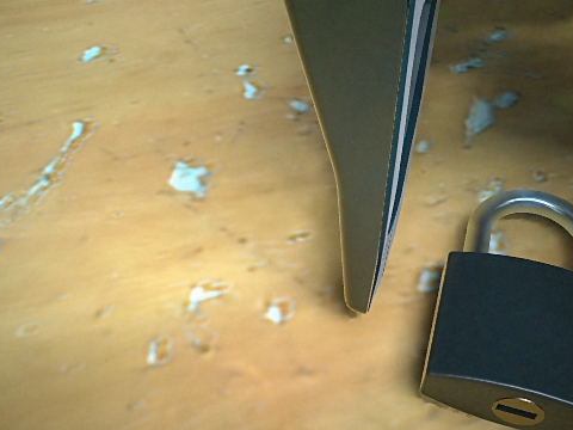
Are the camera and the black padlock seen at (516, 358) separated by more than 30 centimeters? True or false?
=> False.
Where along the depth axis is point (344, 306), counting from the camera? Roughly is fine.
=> 15 centimeters.
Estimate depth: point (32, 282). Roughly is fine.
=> 15 centimeters.
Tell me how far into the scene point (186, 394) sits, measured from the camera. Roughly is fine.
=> 14 centimeters.
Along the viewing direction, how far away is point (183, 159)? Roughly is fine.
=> 18 centimeters.
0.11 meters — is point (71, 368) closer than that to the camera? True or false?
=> False.
